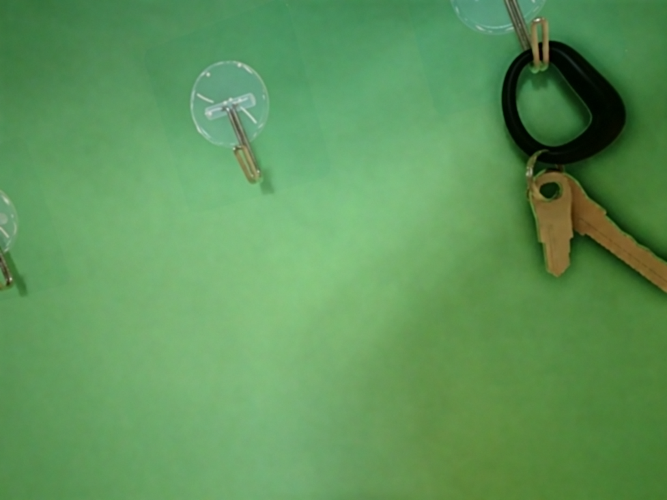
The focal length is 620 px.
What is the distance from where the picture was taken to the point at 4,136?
0.22 metres

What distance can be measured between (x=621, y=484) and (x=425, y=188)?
105mm

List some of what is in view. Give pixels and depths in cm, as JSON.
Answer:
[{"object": "keys", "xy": [571, 216], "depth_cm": 16.6}]

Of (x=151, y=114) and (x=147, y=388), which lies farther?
(x=147, y=388)

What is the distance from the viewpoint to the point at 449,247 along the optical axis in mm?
184

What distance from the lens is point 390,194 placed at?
0.611ft

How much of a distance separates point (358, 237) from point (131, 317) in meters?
0.09

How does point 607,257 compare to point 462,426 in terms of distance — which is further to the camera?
point 462,426

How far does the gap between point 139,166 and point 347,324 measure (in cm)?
8.8

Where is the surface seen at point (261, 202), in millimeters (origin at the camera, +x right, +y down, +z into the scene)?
(-23, -15, 198)

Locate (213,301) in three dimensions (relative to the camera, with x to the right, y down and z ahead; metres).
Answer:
(-0.041, 0.018, 0.210)

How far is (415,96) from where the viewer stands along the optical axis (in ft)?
0.59

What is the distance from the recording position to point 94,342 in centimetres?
22.6

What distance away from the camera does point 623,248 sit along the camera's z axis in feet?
0.54

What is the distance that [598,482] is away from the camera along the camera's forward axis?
0.18 metres

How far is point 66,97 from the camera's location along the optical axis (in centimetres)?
21.1

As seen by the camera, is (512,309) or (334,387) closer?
(512,309)

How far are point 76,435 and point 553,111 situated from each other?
20.4 centimetres
